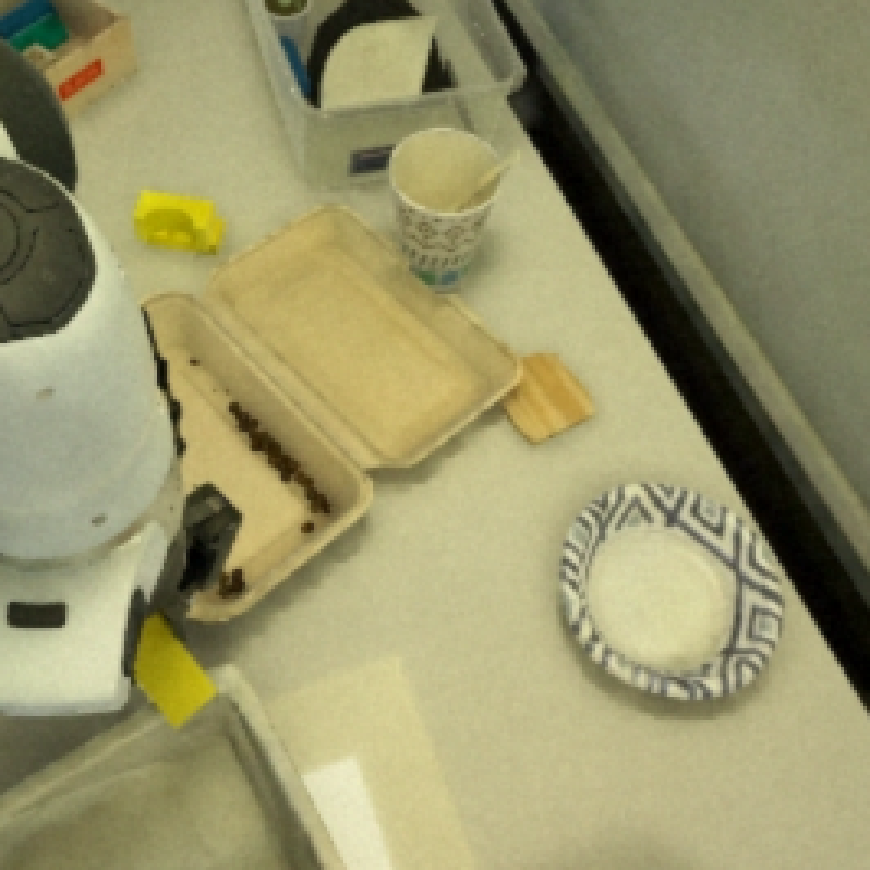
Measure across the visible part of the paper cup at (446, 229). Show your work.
Real size: about 13.3 cm
Edges: (446, 127), (446, 290)
Size in the image = 290 - 127 = 163 px
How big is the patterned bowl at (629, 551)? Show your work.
Real size: about 14.9 cm
Edges: (565, 539), (775, 644)
Size in the image = sqrt((775 - 565)^2 + (644 - 539)^2) = 235 px
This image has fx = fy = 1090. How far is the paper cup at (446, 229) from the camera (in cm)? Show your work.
Depth = focal length * real size / size in the image = 1090 * 13.3 / 163 = 88.9 cm
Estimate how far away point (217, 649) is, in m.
0.721
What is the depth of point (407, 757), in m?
0.691
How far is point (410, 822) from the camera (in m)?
0.669
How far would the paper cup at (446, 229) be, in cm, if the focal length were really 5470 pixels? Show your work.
Depth = focal length * real size / size in the image = 5470 * 13.3 / 163 = 446.3 cm
